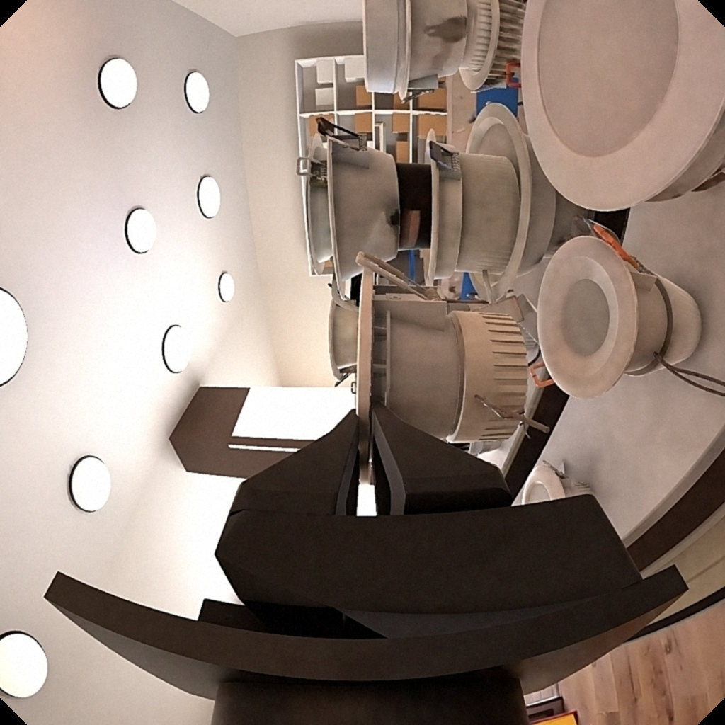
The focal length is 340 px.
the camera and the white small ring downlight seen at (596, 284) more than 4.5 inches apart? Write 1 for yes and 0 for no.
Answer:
1
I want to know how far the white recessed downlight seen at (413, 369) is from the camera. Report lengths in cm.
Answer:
13.2 centimeters
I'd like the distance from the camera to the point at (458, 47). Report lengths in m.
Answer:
0.200 meters
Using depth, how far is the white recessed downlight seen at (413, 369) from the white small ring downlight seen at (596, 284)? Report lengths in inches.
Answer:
4.6 inches
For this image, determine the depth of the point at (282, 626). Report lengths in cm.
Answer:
6.5 centimeters
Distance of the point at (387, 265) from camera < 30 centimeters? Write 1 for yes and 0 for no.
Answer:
1
